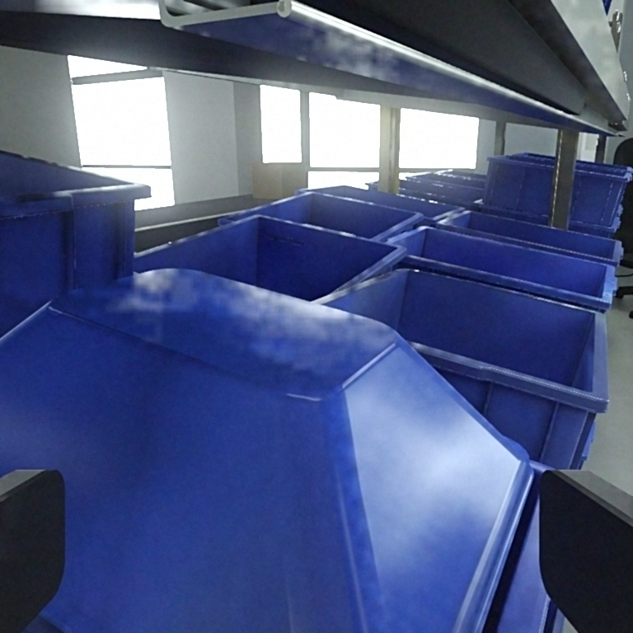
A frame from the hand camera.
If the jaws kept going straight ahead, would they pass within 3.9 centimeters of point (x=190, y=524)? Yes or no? no
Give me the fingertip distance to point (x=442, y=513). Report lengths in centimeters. 25.9 centimeters
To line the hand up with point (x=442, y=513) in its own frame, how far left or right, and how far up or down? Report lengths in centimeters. right: 7.8 centimeters and down: 8.3 centimeters
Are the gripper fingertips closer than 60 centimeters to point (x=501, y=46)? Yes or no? yes
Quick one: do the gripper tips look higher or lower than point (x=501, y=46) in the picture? lower
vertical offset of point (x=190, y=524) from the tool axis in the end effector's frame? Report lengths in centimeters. down: 6.9 centimeters
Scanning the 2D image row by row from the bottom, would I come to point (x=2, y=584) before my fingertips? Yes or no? yes
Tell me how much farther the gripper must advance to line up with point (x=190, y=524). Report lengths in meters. 0.179 meters
